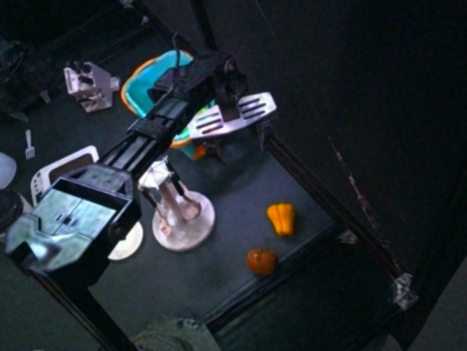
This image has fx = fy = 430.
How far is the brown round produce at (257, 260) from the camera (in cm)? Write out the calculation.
Real size: about 6.0 cm
Edges: (246, 259), (277, 263)
Apparent size = sqrt((277 - 246)^2 + (263 - 259)^2) = 31 px
Distance = focal length * real size / apparent size = 430 * 6.0 / 31 = 83.2 cm
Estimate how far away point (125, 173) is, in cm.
46.3
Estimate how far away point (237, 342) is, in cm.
77.7
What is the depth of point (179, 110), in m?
0.54
